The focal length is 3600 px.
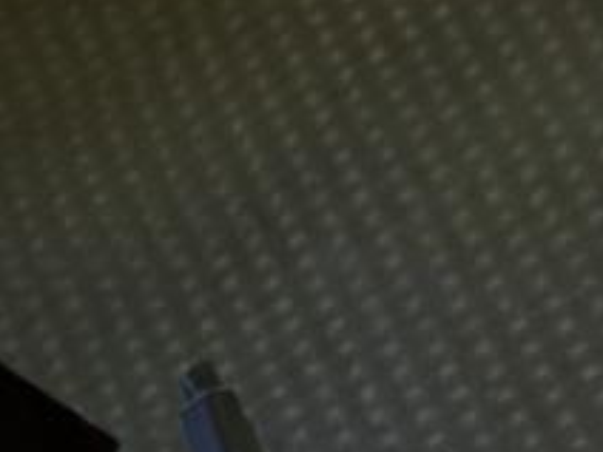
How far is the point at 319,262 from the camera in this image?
2.286m

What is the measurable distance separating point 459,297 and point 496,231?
0.160ft

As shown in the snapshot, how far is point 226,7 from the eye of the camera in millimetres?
2458

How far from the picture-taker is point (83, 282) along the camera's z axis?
2.380 m

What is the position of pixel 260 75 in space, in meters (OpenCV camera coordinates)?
(-0.027, -0.101, 2.405)

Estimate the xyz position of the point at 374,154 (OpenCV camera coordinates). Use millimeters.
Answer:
(47, -46, 2314)

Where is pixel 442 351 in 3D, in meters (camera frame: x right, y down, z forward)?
(0.086, 0.076, 2.196)

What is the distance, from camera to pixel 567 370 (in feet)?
7.017

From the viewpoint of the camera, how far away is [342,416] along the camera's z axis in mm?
2206

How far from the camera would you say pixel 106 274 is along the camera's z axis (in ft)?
7.789

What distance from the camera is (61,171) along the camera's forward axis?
96.42 inches

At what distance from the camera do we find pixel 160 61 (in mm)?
2461

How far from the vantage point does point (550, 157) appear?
223.8 cm
